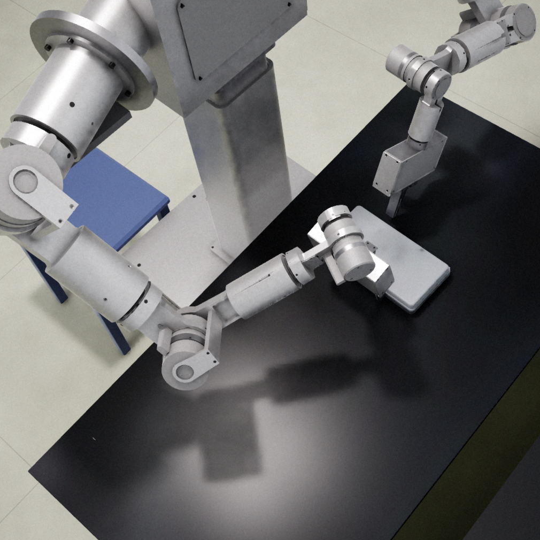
More than 60 centimetres between the camera and the spot at pixel x=72, y=243? yes
Is the spot at pixel x=509, y=195 set back farther from the camera than the spot at pixel x=153, y=281? no
For this image, is the camera closer to the spot at pixel x=314, y=326 or not, when compared with the spot at pixel x=258, y=278? no
From this vantage point, how far off is the spot at pixel x=369, y=390? Round it. 163 centimetres
what depth is the spot at pixel x=471, y=286 at
Round it. 171 centimetres
Between the spot at pixel x=509, y=195 and the spot at pixel x=369, y=390, what's the distance? Round it. 54 centimetres
